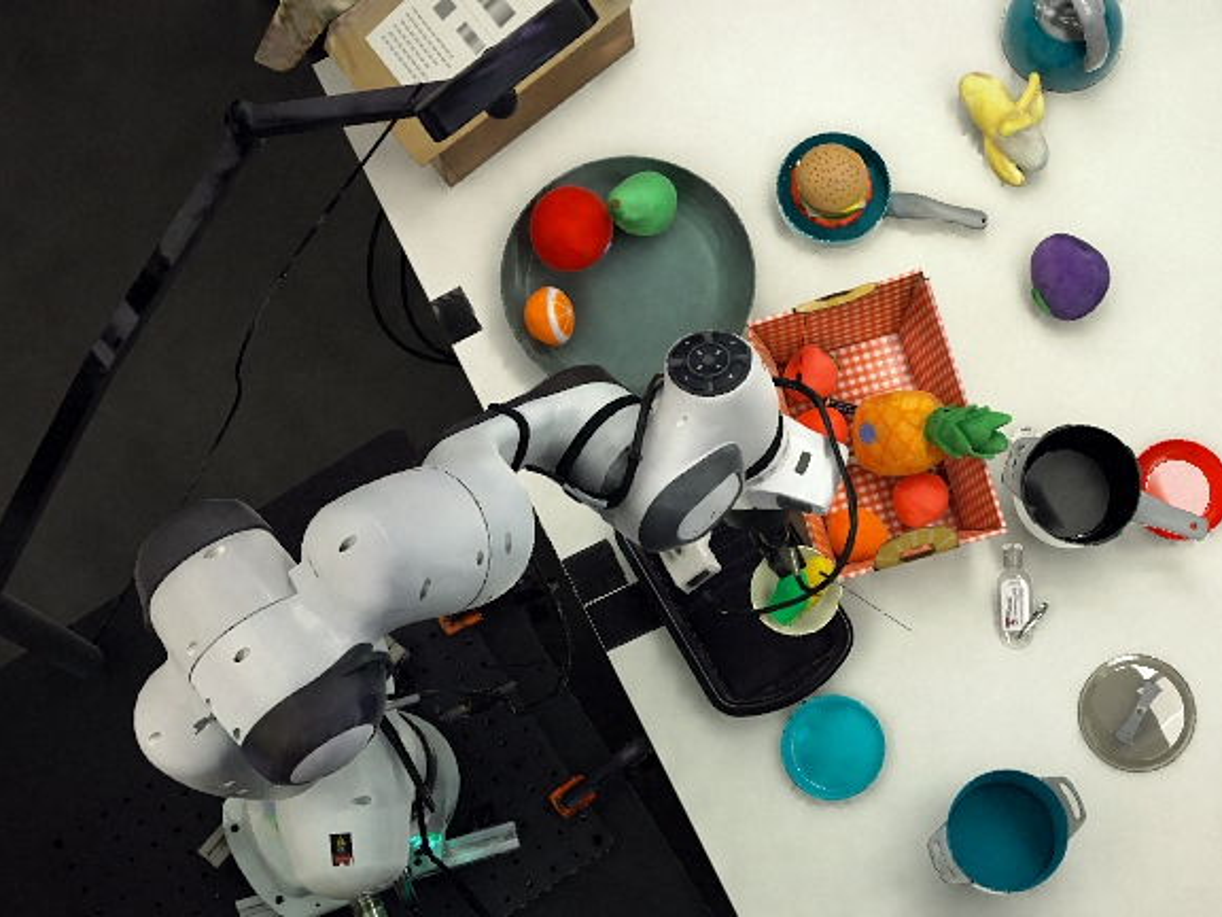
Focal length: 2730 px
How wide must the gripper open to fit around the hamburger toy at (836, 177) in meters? Approx. 0.08 m.
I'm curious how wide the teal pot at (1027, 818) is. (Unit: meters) Approx. 0.12 m.
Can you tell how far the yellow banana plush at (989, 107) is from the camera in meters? Approx. 2.68 m.
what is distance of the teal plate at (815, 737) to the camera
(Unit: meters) Approx. 2.60 m.
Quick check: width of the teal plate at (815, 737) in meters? Approx. 0.10 m.
